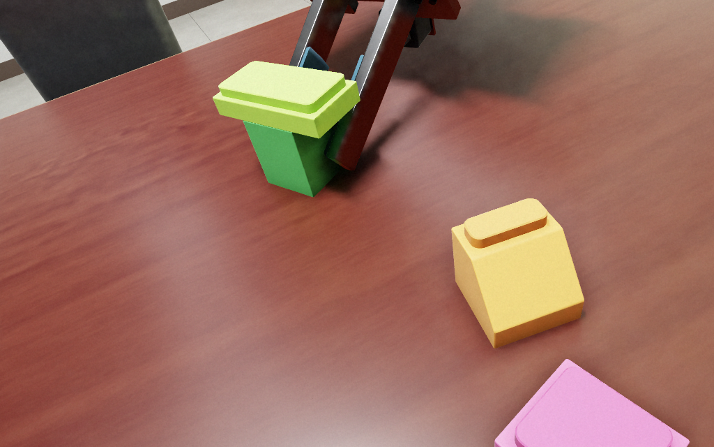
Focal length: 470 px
**Question:** 6 centimetres: is the yellow sloped brick at [521, 244] wider than that? Answer yes or no.
**Answer:** No.

**Question:** Judging from the image, how far is the lime green flat plate at [280, 101] from the tall green brick at [309, 170]?
**Answer:** Approx. 3.7 centimetres.

**Question:** What distance separates the yellow sloped brick at [521, 244] from the camera?
**Answer:** Approx. 15.1 centimetres.

